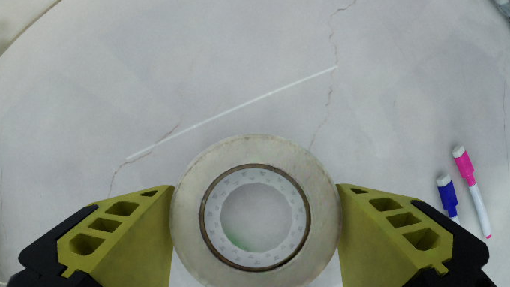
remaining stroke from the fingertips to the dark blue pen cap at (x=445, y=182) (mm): 33
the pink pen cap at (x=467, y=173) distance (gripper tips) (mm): 206
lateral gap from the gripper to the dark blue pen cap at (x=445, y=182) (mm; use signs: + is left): -165
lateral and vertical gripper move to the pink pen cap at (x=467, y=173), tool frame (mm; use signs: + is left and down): -200, 35
